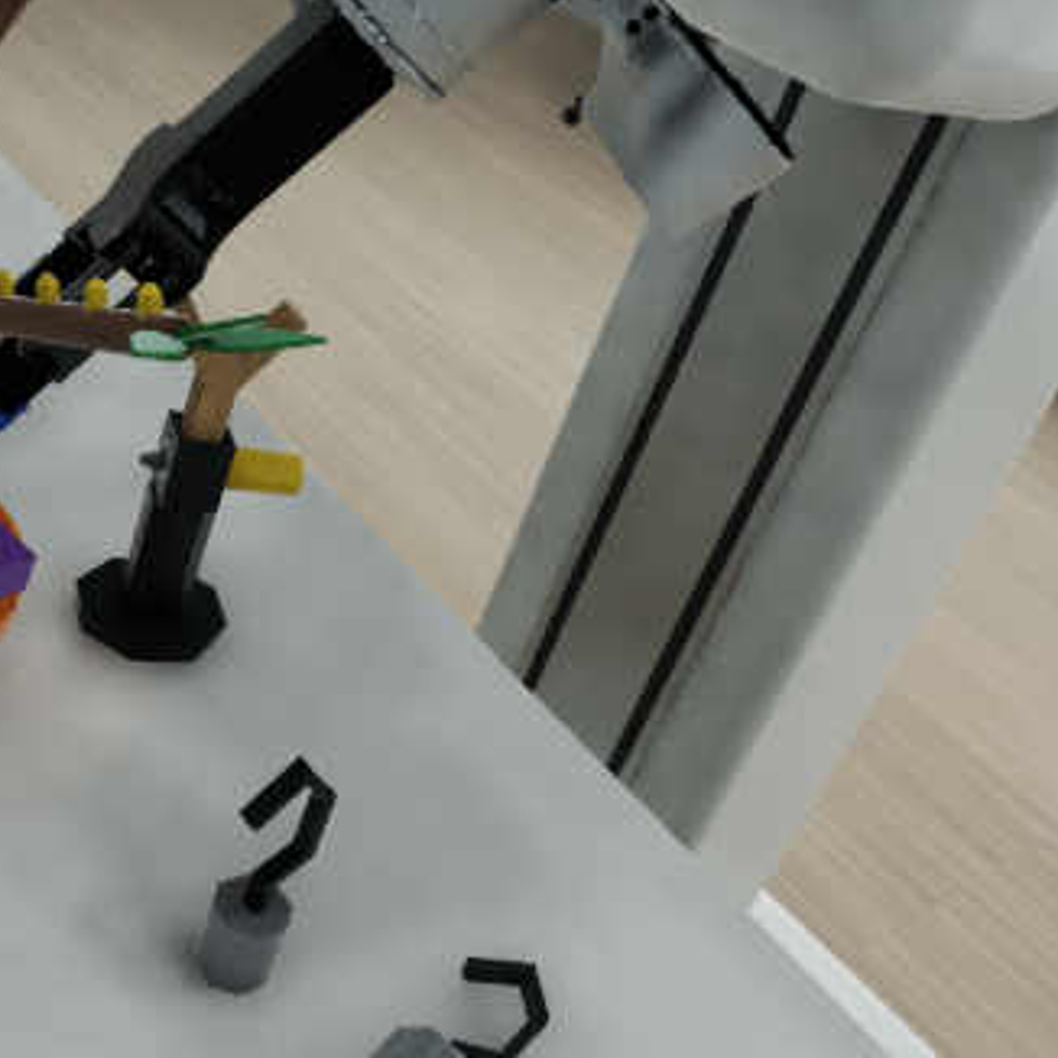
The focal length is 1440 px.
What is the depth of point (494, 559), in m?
2.108
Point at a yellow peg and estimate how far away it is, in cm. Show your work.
Pixel: (290, 472)
Opposite edges: (230, 468), (304, 475)
Size in the image = sqrt((304 - 230)**2 + (475 - 468)**2) = 74 px
Real size ~ 2.6 cm
Depth = focal length * real size / size in the image = 1440 * 2.6 / 74 = 50.6 cm
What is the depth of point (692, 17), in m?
0.564
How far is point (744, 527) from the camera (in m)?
0.760
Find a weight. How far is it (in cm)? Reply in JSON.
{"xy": [235, 949], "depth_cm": 37.9}
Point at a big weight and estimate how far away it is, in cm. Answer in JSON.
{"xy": [485, 971], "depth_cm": 40.1}
